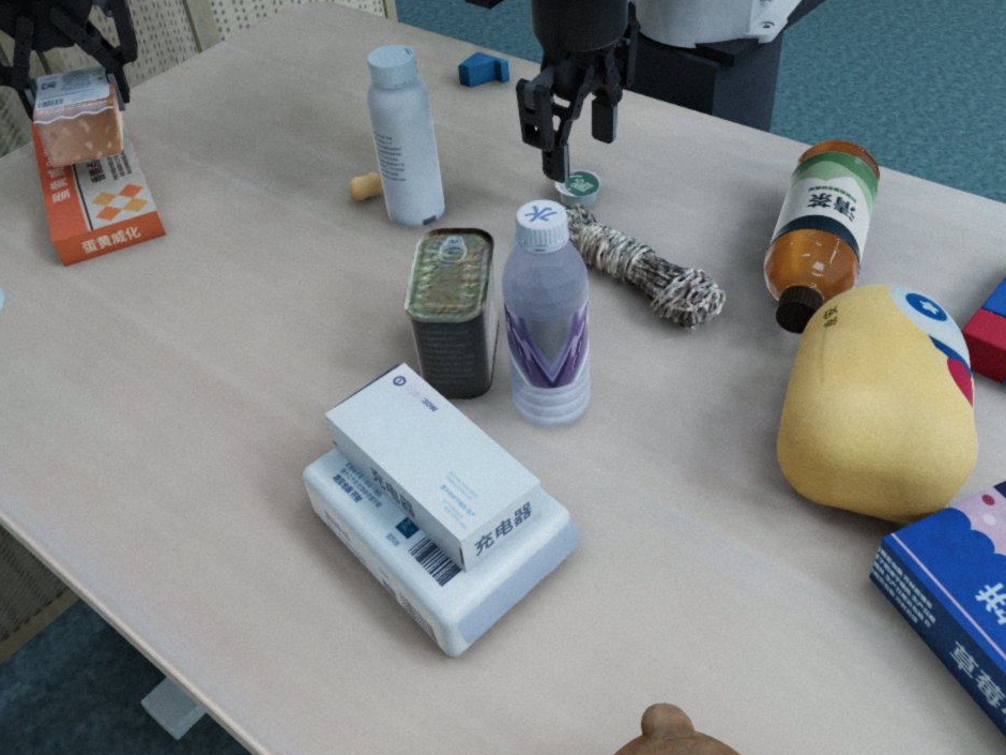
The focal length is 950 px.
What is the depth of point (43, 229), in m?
0.889
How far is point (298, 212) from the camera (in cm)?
87.7
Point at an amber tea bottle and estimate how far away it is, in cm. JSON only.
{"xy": [809, 222], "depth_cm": 69.9}
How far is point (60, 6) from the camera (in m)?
0.792
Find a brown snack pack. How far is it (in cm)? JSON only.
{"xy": [86, 114], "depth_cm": 82.0}
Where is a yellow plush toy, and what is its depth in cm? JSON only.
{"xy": [875, 365], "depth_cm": 55.6}
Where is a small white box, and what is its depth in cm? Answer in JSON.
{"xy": [410, 429], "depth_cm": 57.0}
